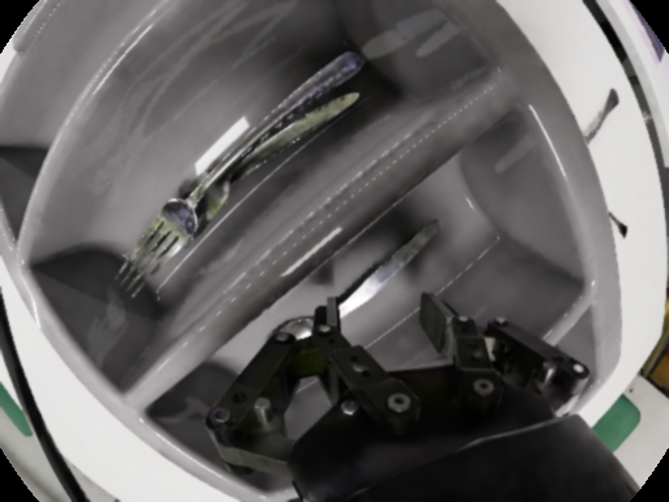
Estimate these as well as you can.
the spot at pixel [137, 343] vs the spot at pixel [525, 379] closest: The spot at pixel [525, 379].
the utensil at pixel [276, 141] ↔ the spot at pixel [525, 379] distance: 18.5cm.
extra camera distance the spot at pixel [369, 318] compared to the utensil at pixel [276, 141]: 4.1cm.
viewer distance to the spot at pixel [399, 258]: 18.4cm.
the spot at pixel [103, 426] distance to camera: 25.1cm.
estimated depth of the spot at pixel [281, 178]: 16.7cm.
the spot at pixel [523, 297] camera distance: 13.7cm.
